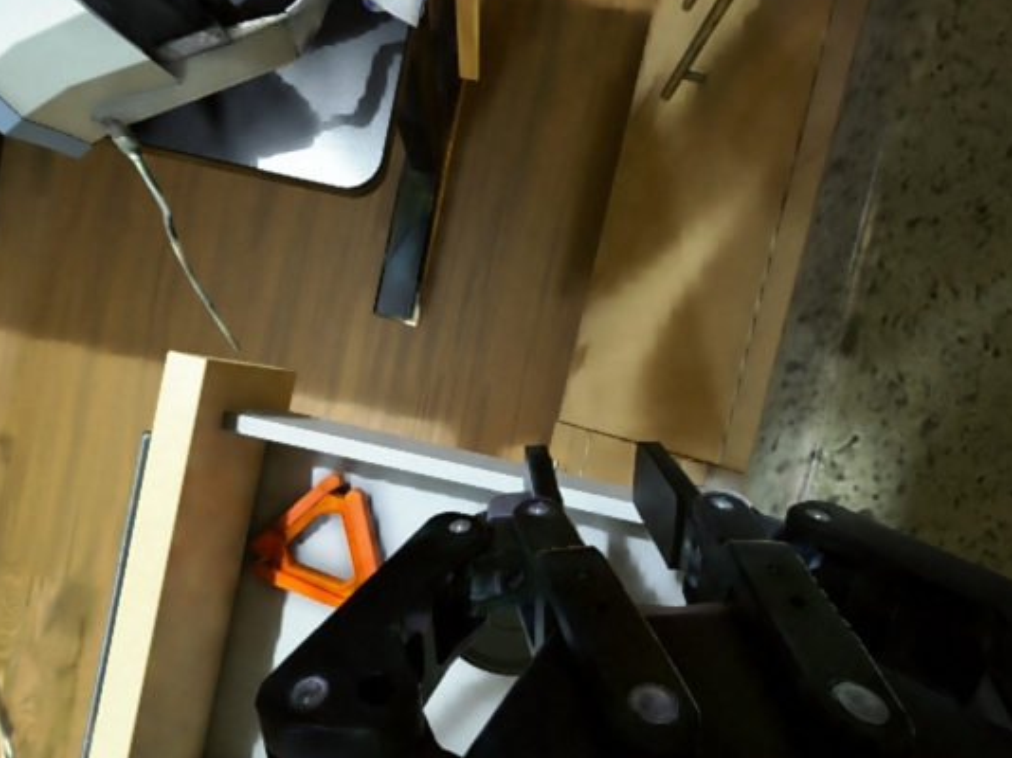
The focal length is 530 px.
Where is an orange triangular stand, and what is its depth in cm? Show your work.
Pixel: (283, 567)
Opposite edges: (281, 587), (369, 508)
Apparent size = sqrt((369 - 281)**2 + (587 - 508)**2) = 118 px
Real size ~ 7.2 cm
Depth = focal length * real size / apparent size = 530 * 7.2 / 118 = 32.3 cm
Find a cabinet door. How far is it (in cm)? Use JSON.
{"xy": [658, 385], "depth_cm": 44.9}
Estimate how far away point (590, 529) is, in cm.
33.3
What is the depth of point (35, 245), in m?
1.04
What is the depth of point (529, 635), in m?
0.12
